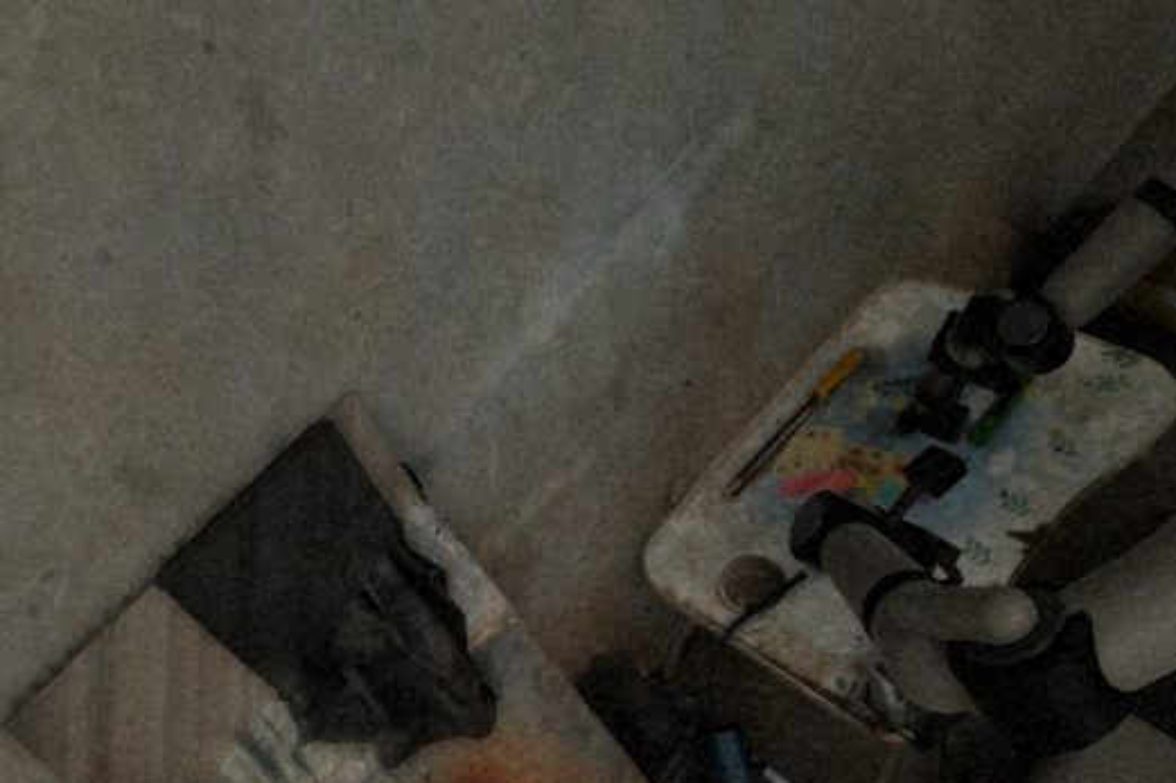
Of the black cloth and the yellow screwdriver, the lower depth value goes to the black cloth.
